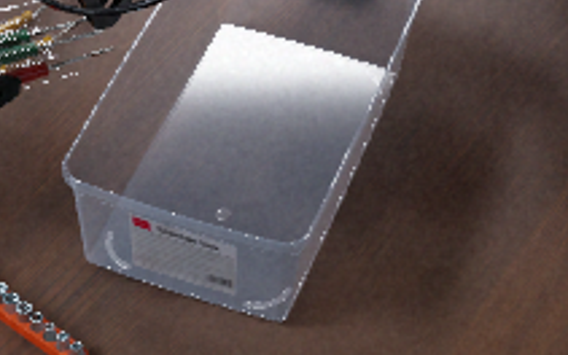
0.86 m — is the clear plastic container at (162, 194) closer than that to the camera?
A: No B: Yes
A: No
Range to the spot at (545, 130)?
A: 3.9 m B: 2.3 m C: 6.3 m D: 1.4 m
D: 1.4 m
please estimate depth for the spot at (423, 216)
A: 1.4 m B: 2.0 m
A: 1.4 m
